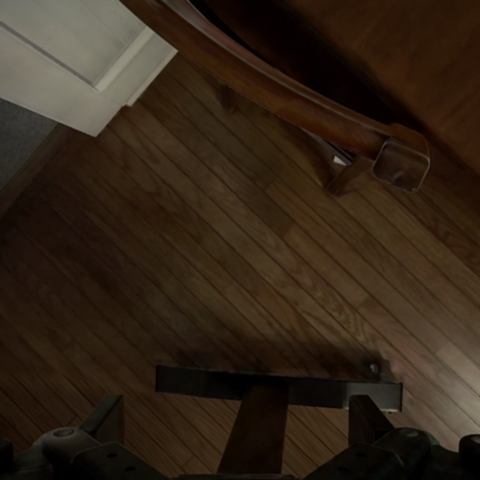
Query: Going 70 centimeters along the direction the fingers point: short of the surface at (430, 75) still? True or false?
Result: False.
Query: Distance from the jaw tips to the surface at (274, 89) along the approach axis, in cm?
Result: 15.2 centimeters.
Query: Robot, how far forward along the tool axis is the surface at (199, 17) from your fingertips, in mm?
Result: 206 millimeters.
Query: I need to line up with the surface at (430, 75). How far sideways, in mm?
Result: 202 millimeters right.
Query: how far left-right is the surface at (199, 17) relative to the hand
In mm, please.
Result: 33 millimeters left.
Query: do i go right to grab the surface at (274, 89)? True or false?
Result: True.
